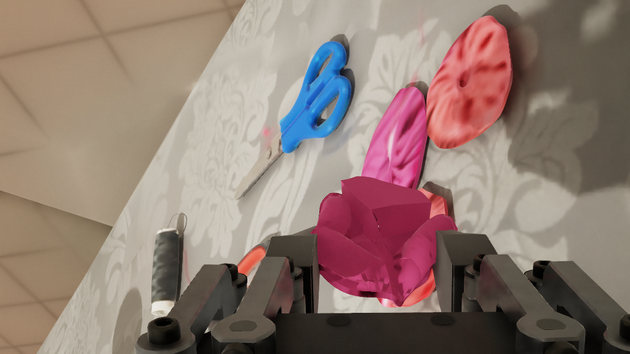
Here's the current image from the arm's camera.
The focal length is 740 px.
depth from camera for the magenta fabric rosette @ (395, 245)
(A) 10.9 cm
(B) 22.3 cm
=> (B) 22.3 cm
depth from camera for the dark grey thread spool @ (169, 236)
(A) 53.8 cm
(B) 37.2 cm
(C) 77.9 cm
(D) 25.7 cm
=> (A) 53.8 cm
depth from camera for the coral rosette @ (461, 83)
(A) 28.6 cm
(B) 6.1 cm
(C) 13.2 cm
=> (A) 28.6 cm
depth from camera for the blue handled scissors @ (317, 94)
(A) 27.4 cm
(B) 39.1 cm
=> (B) 39.1 cm
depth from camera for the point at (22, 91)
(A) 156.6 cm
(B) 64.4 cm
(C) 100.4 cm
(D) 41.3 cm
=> (B) 64.4 cm
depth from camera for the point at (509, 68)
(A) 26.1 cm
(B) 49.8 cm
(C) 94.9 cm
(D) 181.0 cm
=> (A) 26.1 cm
